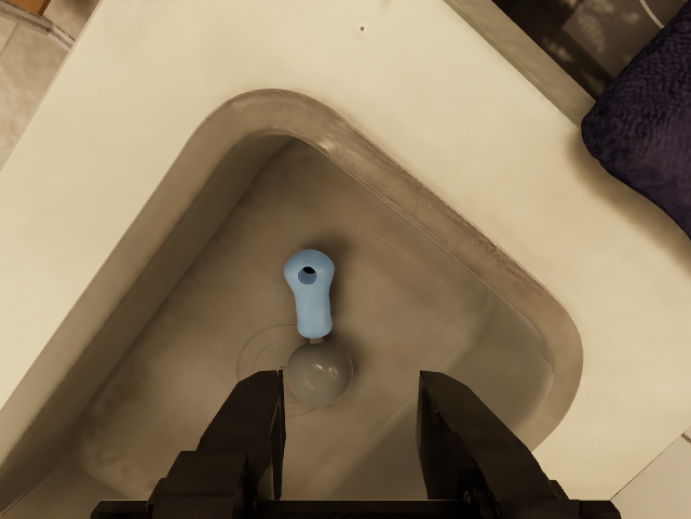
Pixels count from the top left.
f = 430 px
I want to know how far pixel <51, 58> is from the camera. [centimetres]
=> approx. 75.7 cm
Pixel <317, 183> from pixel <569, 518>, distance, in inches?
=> approx. 6.8 in
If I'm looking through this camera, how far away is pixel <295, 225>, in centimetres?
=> approx. 22.0 cm
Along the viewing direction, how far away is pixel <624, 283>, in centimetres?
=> approx. 16.6 cm
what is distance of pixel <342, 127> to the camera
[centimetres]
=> approx. 14.5 cm
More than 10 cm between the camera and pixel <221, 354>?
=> yes
